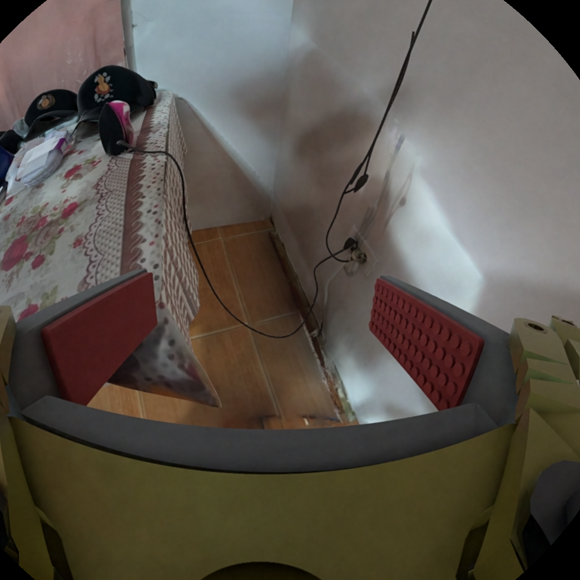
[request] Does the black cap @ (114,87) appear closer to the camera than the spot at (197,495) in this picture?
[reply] no
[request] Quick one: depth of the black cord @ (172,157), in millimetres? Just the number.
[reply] 348
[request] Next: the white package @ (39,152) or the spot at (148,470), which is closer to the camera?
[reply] spot at (148,470)
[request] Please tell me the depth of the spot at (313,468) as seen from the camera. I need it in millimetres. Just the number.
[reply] 18
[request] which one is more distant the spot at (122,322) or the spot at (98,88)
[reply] spot at (98,88)
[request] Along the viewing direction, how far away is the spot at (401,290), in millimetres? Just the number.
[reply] 79
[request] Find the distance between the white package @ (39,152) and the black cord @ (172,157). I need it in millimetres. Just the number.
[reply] 328
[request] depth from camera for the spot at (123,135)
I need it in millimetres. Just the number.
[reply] 324
